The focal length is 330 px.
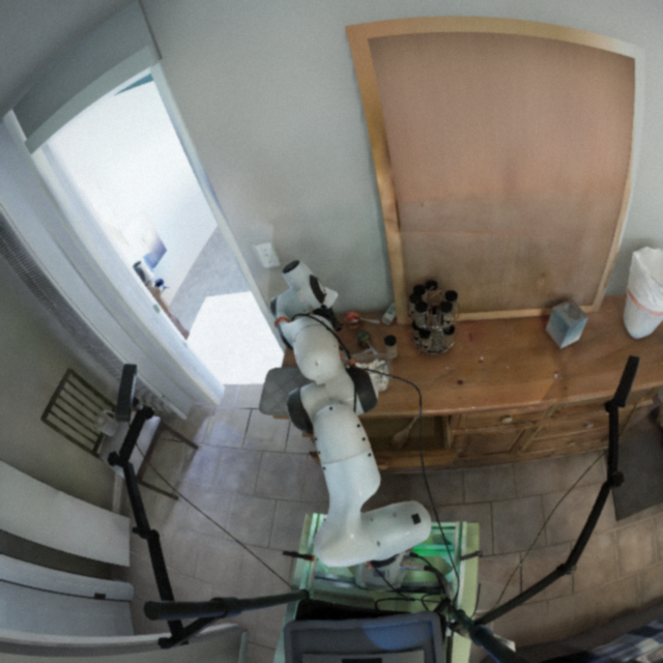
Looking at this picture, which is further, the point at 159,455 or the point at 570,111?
the point at 159,455

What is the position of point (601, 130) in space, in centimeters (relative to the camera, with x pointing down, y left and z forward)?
(-61.2, -82.0, 60.6)

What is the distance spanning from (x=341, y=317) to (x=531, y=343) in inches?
31.62

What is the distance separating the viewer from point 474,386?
1.043 m

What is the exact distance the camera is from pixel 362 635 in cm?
56.0

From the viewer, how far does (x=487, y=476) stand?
1568 millimetres

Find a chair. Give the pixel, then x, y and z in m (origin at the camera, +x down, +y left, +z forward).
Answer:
(107,444), at (0.732, 1.448, 1.663)

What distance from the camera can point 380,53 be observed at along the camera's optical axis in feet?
2.029

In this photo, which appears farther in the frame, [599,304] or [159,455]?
[159,455]

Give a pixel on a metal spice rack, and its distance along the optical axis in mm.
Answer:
(438,334), 1213 mm

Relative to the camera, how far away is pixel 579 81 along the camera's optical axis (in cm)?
52.8

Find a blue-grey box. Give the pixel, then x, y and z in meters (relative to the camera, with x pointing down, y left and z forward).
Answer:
[561,332], at (0.002, -0.861, 1.003)

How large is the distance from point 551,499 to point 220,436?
217.4 centimetres

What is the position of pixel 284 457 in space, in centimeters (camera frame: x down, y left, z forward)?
(79.7, 29.8, 193.9)

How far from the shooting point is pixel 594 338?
3.348 feet

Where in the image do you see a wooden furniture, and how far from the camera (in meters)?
[587, 435], 1.267 meters

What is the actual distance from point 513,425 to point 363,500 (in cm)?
91.4

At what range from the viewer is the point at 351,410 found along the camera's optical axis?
648 mm

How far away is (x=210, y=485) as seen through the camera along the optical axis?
1895 mm

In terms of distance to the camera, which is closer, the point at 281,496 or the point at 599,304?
the point at 599,304

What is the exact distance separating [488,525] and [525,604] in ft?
1.734
